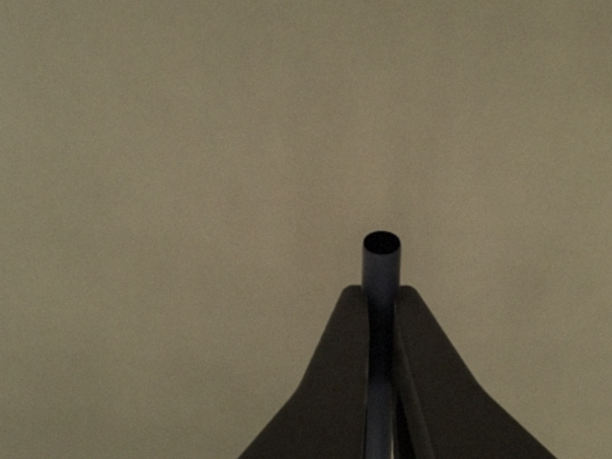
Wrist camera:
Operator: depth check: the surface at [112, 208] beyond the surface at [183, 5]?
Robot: Yes
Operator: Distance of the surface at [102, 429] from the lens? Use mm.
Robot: 239 mm
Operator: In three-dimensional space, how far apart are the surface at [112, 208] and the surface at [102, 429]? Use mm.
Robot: 72 mm
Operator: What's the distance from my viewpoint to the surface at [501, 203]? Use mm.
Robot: 189 mm
